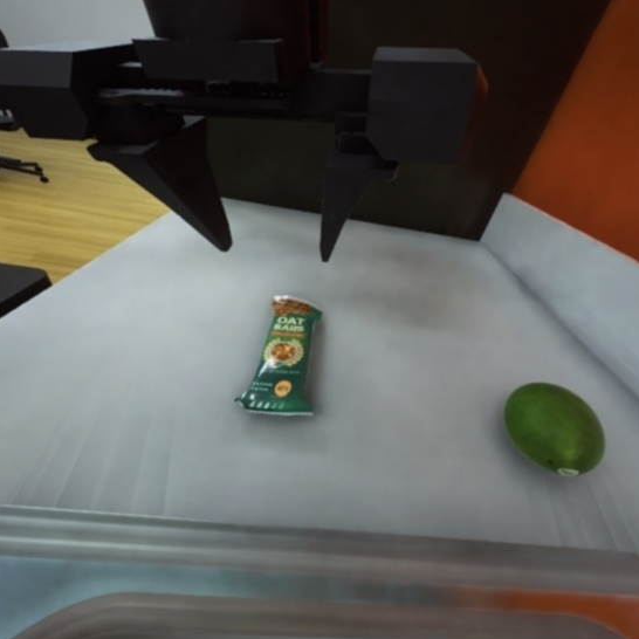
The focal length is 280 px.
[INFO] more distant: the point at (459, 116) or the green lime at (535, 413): green lime at (535, 413)
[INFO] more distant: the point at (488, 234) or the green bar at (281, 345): point at (488, 234)
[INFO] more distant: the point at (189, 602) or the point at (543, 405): point at (543, 405)
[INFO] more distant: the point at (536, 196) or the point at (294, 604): point at (536, 196)
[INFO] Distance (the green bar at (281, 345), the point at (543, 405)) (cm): 19.2
